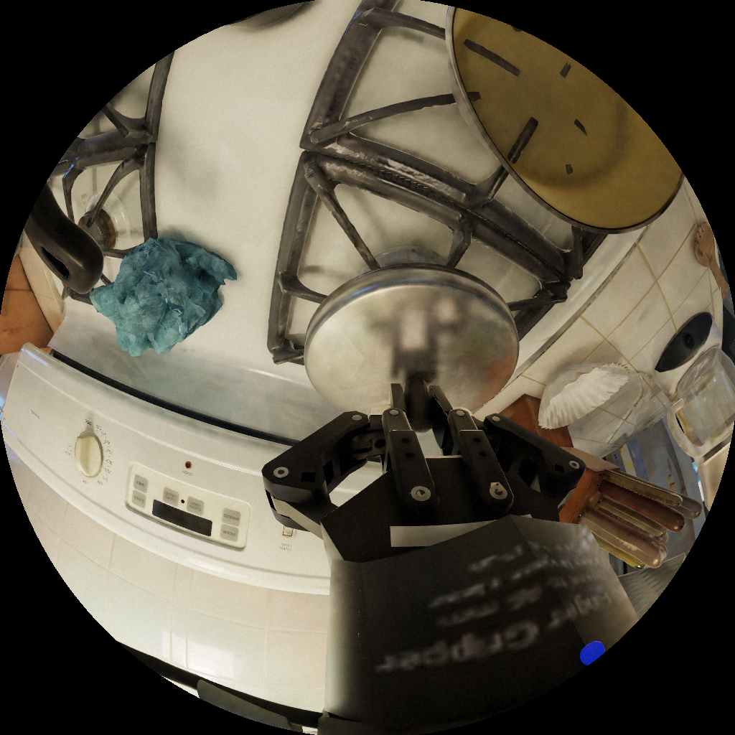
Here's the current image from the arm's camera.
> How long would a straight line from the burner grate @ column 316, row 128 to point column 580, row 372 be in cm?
32.7
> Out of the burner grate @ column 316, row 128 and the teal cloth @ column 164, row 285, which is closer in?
burner grate
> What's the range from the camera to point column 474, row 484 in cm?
7.4
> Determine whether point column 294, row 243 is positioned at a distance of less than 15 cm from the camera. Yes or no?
No
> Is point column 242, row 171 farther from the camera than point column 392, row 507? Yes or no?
Yes
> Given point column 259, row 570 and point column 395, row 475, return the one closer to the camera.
point column 395, row 475
